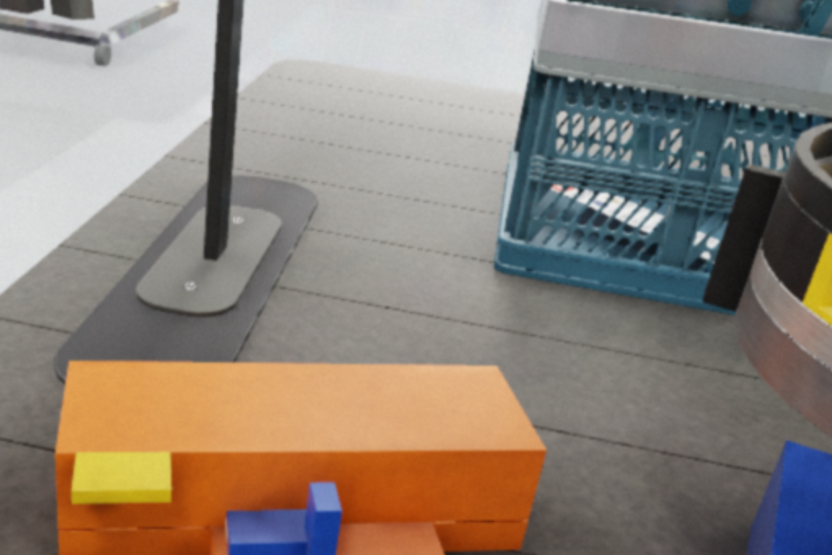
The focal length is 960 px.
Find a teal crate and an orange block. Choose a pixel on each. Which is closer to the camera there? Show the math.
Teal crate: pixel (744, 31), depth ~ 46.3 cm
Orange block: pixel (284, 461), depth ~ 30.2 cm
Depths: 30.2 < 46.3
Answer: orange block
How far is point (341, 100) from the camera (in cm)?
83.3
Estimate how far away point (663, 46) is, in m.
0.473
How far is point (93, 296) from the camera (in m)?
0.469
